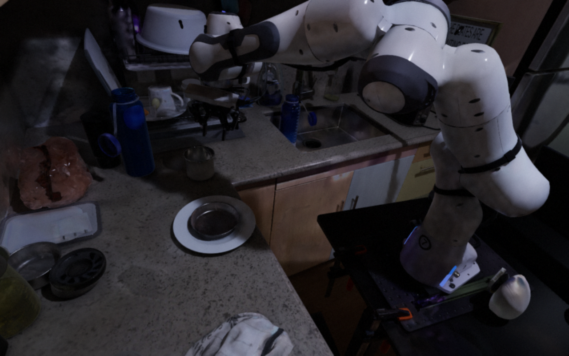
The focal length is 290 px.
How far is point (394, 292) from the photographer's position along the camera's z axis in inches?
31.40

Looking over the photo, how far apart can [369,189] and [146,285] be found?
1.12 m

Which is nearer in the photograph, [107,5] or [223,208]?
[223,208]

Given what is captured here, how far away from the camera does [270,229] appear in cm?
128.7

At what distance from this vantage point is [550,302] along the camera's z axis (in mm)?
836

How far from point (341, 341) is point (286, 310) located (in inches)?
39.58

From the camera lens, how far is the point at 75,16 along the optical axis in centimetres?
103.1

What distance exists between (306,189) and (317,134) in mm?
533

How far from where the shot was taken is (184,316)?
24.36 inches

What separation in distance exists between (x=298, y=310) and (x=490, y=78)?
563mm

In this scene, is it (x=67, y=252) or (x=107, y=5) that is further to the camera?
(x=107, y=5)

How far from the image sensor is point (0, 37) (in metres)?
0.97

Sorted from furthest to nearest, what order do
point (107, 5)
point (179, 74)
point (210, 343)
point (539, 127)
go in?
1. point (539, 127)
2. point (179, 74)
3. point (107, 5)
4. point (210, 343)

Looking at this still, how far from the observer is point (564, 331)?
0.77m

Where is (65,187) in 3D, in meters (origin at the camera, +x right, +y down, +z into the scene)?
(-0.604, 0.026, 0.811)

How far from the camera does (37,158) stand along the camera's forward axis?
30.24 inches

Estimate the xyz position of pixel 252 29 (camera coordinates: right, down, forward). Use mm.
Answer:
(-59, -272, 540)

